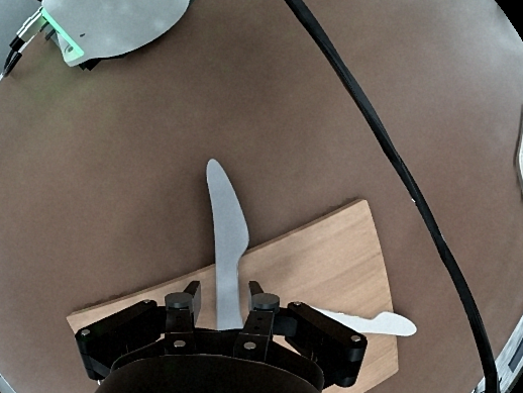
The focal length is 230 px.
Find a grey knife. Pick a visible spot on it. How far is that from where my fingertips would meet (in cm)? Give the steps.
Where the fingertips would meet: at (224, 293), depth ≈ 17.6 cm
Grey knife: at (227, 247), depth ≈ 18.1 cm
Ahead = object depth - fingertip depth = 18.1 - 17.6 = 0.5 cm
Right of the fingertips ≈ 0.3 cm
Down from the fingertips ≈ -3.8 cm
Total distance = √(ahead² + right² + down²) = √(0.5² + 0.3² + (-3.8)²) = 3.8 cm
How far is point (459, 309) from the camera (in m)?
0.201
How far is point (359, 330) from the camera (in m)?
0.182
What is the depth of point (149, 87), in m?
0.197
